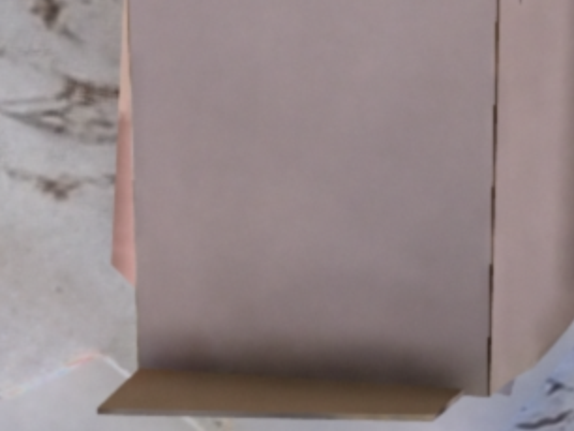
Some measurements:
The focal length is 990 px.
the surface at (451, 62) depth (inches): 5.9
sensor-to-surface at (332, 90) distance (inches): 6.1
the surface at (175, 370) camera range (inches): 6.8
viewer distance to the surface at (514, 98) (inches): 6.1
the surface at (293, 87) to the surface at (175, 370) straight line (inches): 2.1
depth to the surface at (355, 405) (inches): 6.2
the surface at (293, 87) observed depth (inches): 6.1
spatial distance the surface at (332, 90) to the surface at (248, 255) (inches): 1.2
